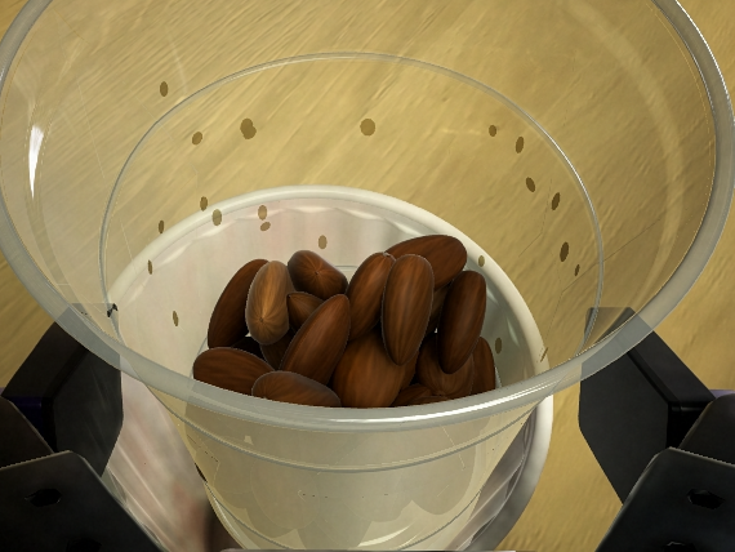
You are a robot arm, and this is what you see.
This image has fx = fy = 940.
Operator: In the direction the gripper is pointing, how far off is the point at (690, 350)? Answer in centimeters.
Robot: The remaining forward travel before the fingers are even with the point at (690, 350) is 15.7 cm.
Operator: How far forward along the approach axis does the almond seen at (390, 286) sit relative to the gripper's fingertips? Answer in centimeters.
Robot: Counting only the direction the gripper points, the almond seen at (390, 286) is ahead of the jaw tips by 2.0 cm.
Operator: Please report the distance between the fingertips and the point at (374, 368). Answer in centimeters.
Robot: From the end effector fingertips to the point at (374, 368) it is 2.4 cm.
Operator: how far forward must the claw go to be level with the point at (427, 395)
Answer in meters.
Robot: To be level with the point at (427, 395), the gripper must still advance 0.024 m.
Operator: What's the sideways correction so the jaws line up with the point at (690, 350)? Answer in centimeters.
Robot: To line the gripper up with the point at (690, 350), it needs to move 12.4 cm to the right.
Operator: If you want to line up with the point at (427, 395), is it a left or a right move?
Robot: The point at (427, 395) lies to the gripper's right.
